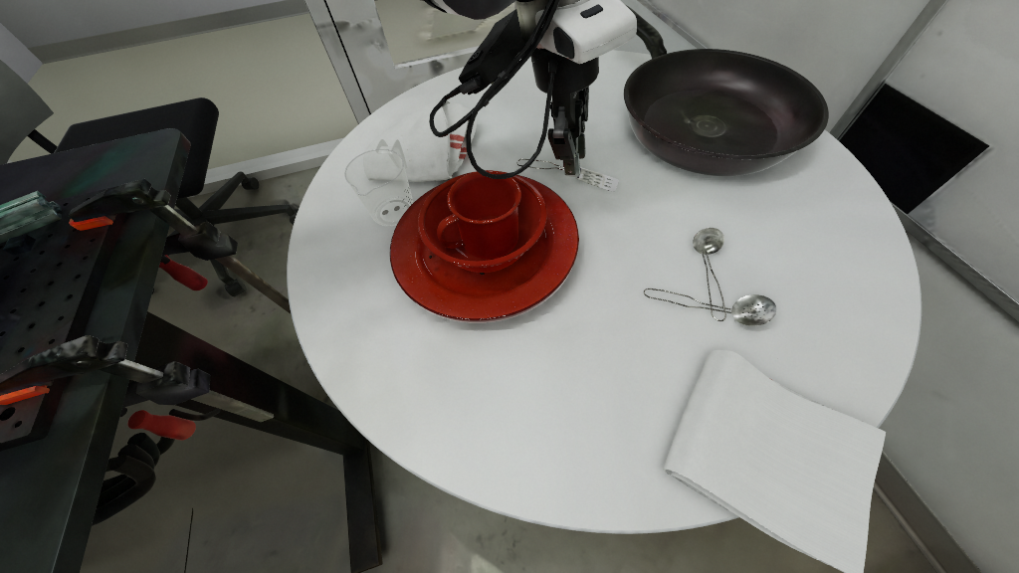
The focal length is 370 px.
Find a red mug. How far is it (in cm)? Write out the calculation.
Location: (470, 190)
Endpoints: (449, 209), (518, 222)
Size in the image = sqrt((518 - 449)**2 + (222 - 209)**2) = 70 px
Actual size ~ 9.0 cm
Distance = focal length * actual size / size in the image = 370 * 9.0 / 70 = 47.6 cm
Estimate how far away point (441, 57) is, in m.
1.599
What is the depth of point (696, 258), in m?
0.509
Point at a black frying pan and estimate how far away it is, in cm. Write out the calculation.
Location: (727, 135)
Endpoints: (628, 77), (807, 145)
Size in the image = sqrt((807 - 628)**2 + (145 - 77)**2) = 191 px
Actual size ~ 30.6 cm
Distance = focal length * actual size / size in the image = 370 * 30.6 / 191 = 59.3 cm
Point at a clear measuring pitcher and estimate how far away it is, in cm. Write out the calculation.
Location: (391, 186)
Endpoints: (366, 151), (406, 209)
Size in the image = sqrt((406 - 366)**2 + (209 - 151)**2) = 70 px
Actual size ~ 9.9 cm
Distance = focal length * actual size / size in the image = 370 * 9.9 / 70 = 52.3 cm
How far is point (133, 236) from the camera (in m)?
0.423
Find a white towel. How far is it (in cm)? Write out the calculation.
Location: (736, 421)
Endpoints: (753, 525), (817, 402)
Size in the image = sqrt((817 - 753)**2 + (525 - 402)**2) = 139 px
Actual size ~ 14.2 cm
Distance = focal length * actual size / size in the image = 370 * 14.2 / 139 = 37.8 cm
